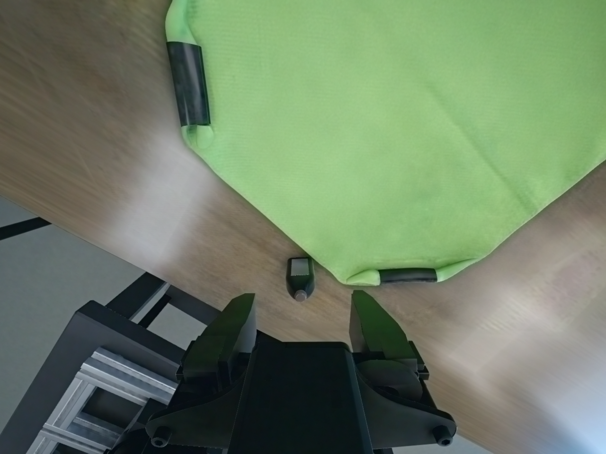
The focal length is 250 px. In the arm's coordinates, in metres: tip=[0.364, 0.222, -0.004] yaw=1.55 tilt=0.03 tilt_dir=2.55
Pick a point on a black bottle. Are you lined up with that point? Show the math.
Black bottle: pixel (305, 275)
Going straight down, the gripper lands at: (301, 254)
Gap right in the picture ≈ 0.002 m
Gap up in the picture ≈ -0.001 m
Picture right, in the arm's axes = (cos(yaw), sin(yaw)) = (cos(1.55), sin(1.55)) = (0.021, 1.000)
Picture up, in the arm's axes = (-sin(yaw), cos(yaw)) = (-1.000, 0.021)
Move = gap right × picture right + gap up × picture up = 0.002 × (0.021, 1.000) + (-0.001) × (-1.000, 0.021) = (0.001, 0.002) m
Goal = tip + move = (0.364, 0.222) + (0.001, 0.002) = (0.365, 0.224) m
Length of the move = √(0.001² + 0.002²) = 0.002 m
Lined up (within 0.02 m)? 0.002 < 0.02, so yes
